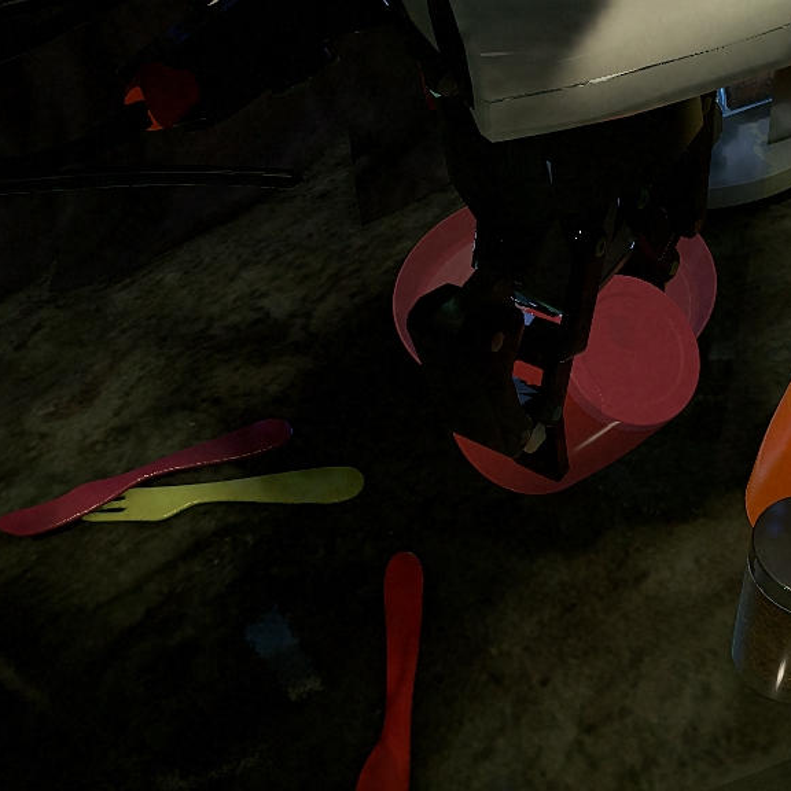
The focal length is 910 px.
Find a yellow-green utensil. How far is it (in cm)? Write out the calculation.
Location: (278, 486)
Opposite edges: (97, 508), (363, 481)
Apparent span = sqrt((363 - 97)^2 + (508 - 481)^2) = 267 px
True span: about 15.3 cm
Distance = focal length * true span / apparent span = 910 * 15.3 / 267 = 52.1 cm
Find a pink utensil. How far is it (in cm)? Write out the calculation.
Location: (257, 434)
Opposite edges: (1, 530), (290, 427)
Apparent span = sqrt((290 - 1)^2 + (530 - 427)^2) = 307 px
True span: about 17.0 cm
Distance = focal length * true span / apparent span = 910 * 17.0 / 307 = 50.4 cm
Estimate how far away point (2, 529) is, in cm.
51.0
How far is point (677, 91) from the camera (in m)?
0.168
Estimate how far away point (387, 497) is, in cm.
48.4
